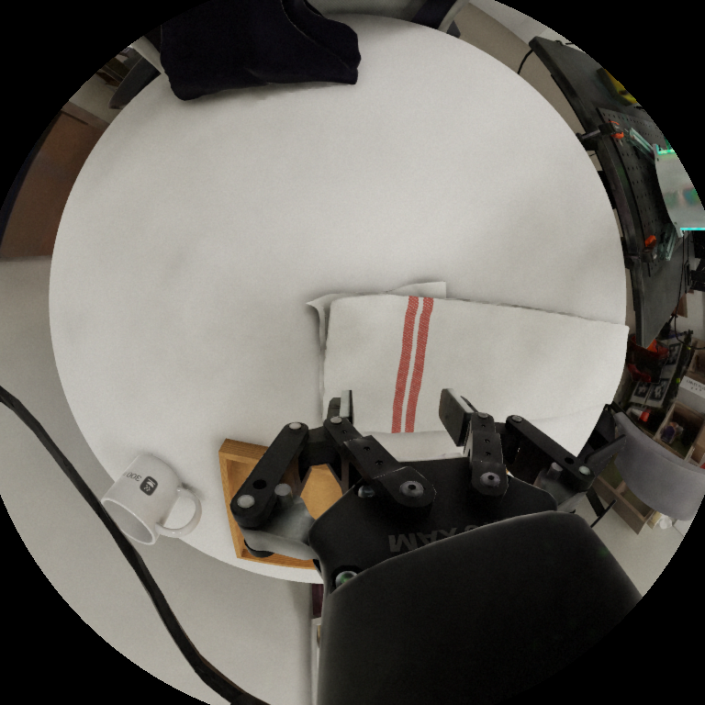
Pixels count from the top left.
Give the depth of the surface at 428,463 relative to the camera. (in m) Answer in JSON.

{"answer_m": 0.090}

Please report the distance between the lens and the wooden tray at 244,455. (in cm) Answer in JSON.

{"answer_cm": 23.8}

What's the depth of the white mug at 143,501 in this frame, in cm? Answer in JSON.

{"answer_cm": 19.2}

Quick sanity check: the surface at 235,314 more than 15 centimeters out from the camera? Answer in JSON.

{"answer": true}

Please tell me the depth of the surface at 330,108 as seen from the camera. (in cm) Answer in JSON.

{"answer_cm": 17.2}

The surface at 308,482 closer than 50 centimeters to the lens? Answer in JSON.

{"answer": true}

